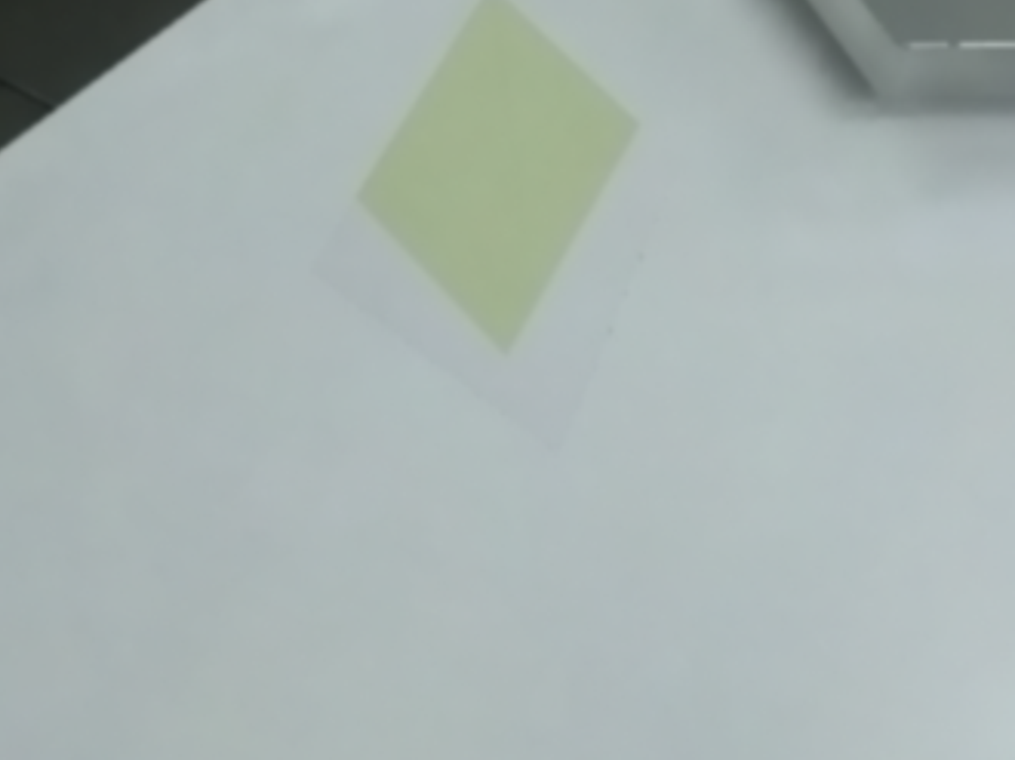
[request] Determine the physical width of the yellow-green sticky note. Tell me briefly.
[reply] Maybe 7.0 centimeters.
